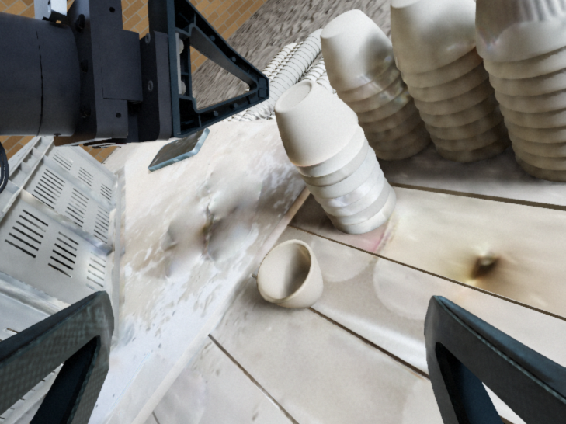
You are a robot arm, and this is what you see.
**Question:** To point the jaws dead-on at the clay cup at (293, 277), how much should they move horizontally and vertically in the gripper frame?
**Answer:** 23 mm to the right, 141 mm down

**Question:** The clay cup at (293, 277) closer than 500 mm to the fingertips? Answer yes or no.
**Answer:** yes

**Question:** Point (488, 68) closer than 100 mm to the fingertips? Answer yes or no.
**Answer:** no

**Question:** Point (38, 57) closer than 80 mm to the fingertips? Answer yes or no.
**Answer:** no

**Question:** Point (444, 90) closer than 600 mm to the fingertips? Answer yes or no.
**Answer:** yes

